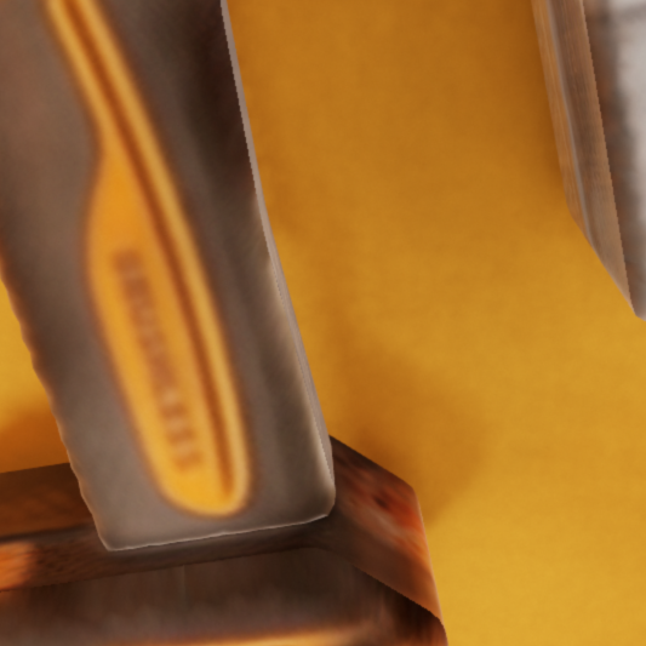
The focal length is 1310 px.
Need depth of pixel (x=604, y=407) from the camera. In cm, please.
Approx. 27.2 centimeters
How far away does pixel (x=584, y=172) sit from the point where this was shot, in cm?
Approx. 21.5 centimeters
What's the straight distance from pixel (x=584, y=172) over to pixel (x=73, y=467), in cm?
Approx. 9.8 centimeters
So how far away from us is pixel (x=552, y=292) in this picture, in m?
Approx. 0.261 meters
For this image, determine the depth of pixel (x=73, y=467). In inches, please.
Approx. 8.7 inches
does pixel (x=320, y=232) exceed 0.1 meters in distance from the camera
Yes
